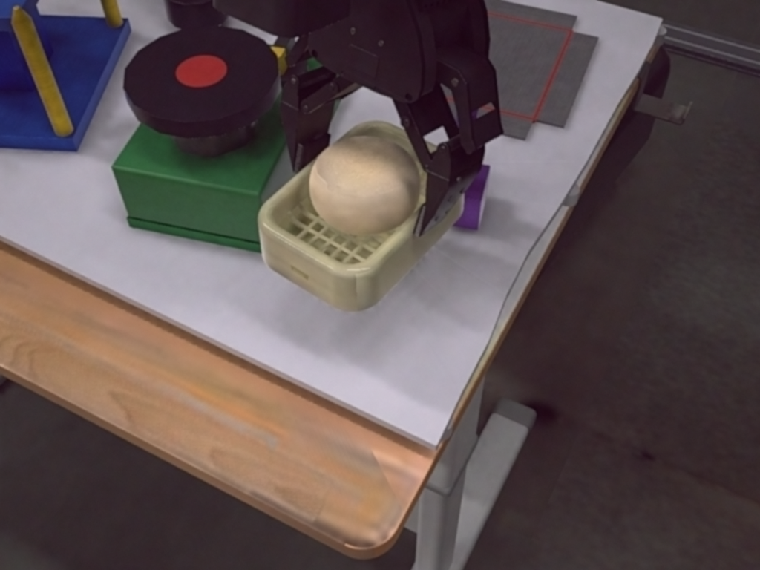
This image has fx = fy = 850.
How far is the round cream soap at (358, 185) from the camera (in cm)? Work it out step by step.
Real span ≈ 6.6 cm
Edges: (309, 185), (420, 185)
Apparent span = 420 − 309 = 111 px
Depth = focal length × real span / apparent span = 850 × 6.6 / 111 = 50.5 cm
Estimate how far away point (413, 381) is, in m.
0.551
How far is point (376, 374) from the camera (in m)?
0.554
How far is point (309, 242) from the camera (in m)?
0.514
